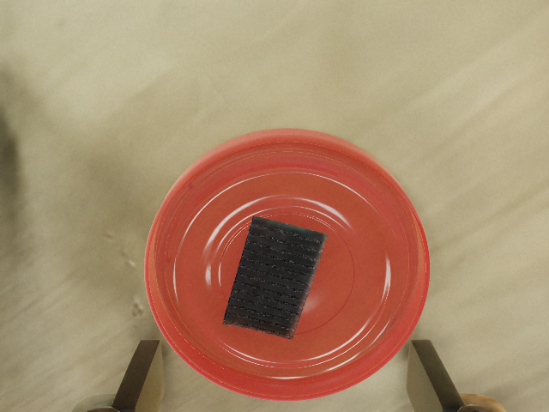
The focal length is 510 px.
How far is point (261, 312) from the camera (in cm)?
16.9
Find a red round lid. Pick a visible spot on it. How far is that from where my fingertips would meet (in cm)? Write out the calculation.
Where the fingertips would meet: at (284, 341), depth ≈ 19.3 cm
Red round lid: at (254, 239), depth ≈ 16.1 cm
Ahead = object depth - fingertip depth = 16.1 - 19.3 = -3.2 cm
Right of the fingertips ≈ -1.0 cm
Down from the fingertips ≈ -4.1 cm
Total distance = sqrt(ahead^2 + right^2 + down^2) = sqrt((-3.2)^2 + (-1.0)^2 + (-4.1)^2) = 5.3 cm
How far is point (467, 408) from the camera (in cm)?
13.8
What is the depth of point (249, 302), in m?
0.167
